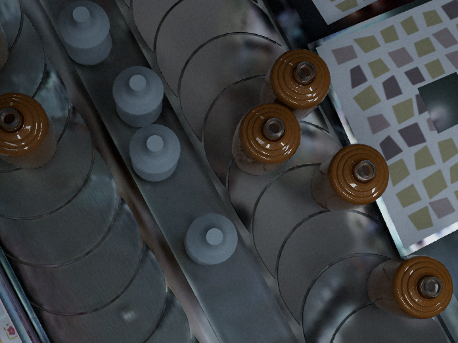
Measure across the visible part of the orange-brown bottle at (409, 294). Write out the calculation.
Physical size: about 8.5 cm
Opposite edges: (409, 255), (409, 318)
Apparent size = 318 - 255 = 63 px
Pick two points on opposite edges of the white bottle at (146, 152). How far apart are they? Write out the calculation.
Physical size: about 6.8 cm
Opposite edges: (129, 152), (180, 152)
Apparent size = 180 - 129 = 51 px
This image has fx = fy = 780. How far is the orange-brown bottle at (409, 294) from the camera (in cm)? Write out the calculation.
Depth = focal length * physical size / apparent size = 780 * 8.5 / 63 = 105.2 cm
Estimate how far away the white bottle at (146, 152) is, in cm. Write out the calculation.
Depth = focal length * physical size / apparent size = 780 * 6.8 / 51 = 104.0 cm
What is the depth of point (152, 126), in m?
1.070
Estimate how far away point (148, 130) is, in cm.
106.4
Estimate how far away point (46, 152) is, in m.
1.051
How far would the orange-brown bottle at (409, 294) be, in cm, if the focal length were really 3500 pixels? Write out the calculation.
Depth = focal length * physical size / apparent size = 3500 * 8.5 / 63 = 472.2 cm
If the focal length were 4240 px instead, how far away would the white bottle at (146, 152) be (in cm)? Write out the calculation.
Depth = focal length * physical size / apparent size = 4240 * 6.8 / 51 = 565.3 cm
